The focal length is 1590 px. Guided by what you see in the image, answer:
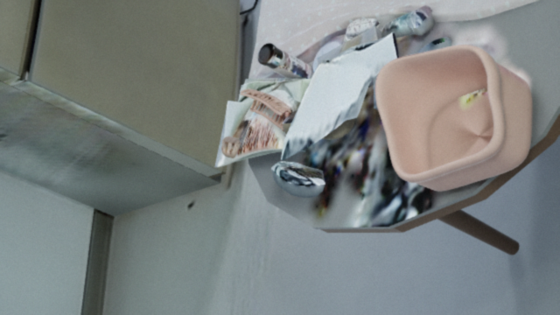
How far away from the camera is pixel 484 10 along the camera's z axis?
275.9 centimetres

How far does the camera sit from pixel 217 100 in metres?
4.235

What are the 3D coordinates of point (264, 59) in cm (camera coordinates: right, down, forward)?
(-2.9, -18.4, 297.9)

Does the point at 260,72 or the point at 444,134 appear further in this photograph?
the point at 260,72

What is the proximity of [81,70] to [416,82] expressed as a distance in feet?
4.607

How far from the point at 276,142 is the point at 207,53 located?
1351mm

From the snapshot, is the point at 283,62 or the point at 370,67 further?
the point at 283,62

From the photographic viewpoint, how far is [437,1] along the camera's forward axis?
2.856 m

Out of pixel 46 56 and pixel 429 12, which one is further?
pixel 46 56

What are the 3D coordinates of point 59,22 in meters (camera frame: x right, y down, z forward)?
(-0.536, -0.328, 3.869)

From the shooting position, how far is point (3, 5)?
12.300 feet

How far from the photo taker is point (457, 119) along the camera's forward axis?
270.5 cm

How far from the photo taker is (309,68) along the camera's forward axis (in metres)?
3.033

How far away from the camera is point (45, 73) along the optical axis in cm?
380.6

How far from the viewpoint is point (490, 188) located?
8.714 feet

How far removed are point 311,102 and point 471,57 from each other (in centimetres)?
37.3

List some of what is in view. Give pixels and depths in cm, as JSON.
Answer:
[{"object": "pink container", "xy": [434, 115], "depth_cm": 273.7}, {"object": "jar", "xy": [301, 68], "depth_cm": 301.6}]

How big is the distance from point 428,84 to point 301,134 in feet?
0.907
